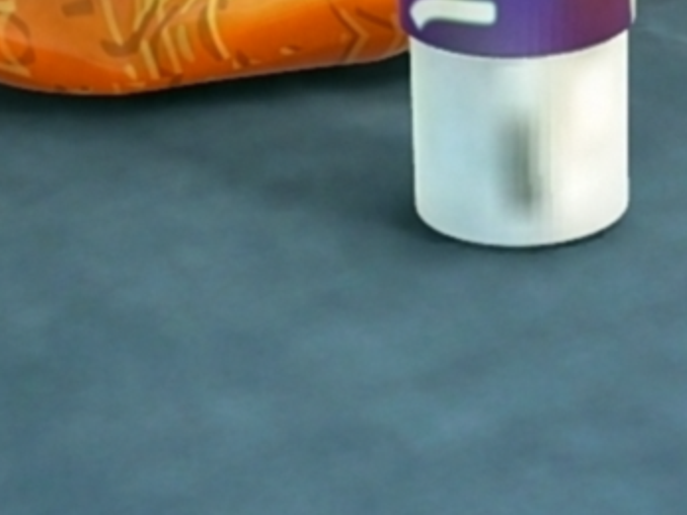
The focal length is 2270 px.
**Question:** Which one's further back, pixel (218, 188) or pixel (453, 391)?
**Answer:** Pixel (218, 188).

**Question:** What's the 3D distance pixel (352, 28) to pixel (601, 113)? Use centimetres.
**Answer:** 7.0 cm.

**Question:** Pixel (228, 107) closer than pixel (601, 113)?
**Answer:** Nope.

**Question:** Out of pixel (601, 24) and pixel (352, 28), which is closer in?
**Answer:** Pixel (601, 24).

**Question:** How far away does pixel (141, 423) sit from the point where this was shot? Use centimetres.
**Answer:** 29.7 cm.

**Question:** What is the direct line distance between pixel (218, 188) and pixel (141, 423)? Use centimetres.
**Answer:** 7.7 cm.

**Question:** How far does pixel (228, 107) sit from pixel (601, 24)? Use centimetres.
**Answer:** 9.1 cm.

